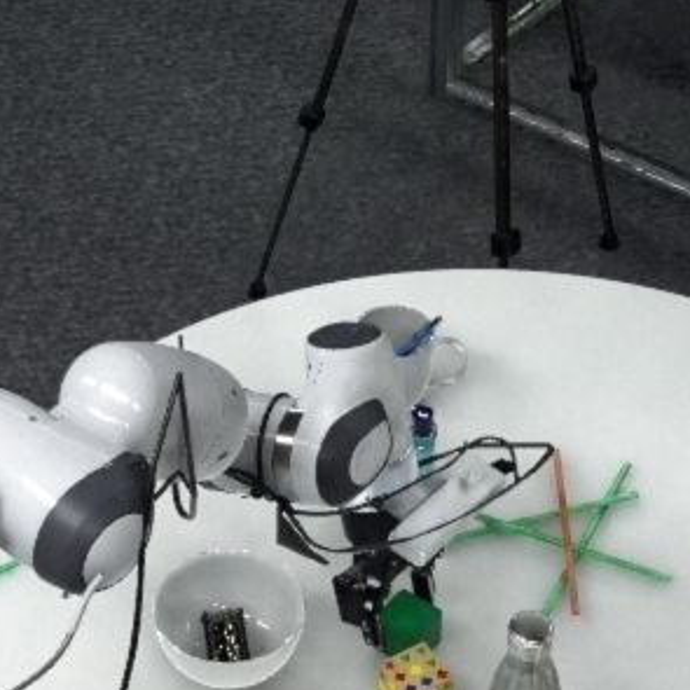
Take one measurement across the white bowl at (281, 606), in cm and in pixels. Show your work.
True size ≈ 15.1 cm
Opposite edges: (152, 618), (303, 618)
Size in the image = 303 − 152 = 151 px
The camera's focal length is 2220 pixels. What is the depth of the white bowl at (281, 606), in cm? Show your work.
Distance = focal length × true size / size in the image = 2220 × 15.1 / 151 = 222.0 cm
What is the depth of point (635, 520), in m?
2.352
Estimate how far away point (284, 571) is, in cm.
223.5
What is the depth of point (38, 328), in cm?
378.3
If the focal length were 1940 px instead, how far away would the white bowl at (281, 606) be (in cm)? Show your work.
Distance = focal length × true size / size in the image = 1940 × 15.1 / 151 = 194.0 cm
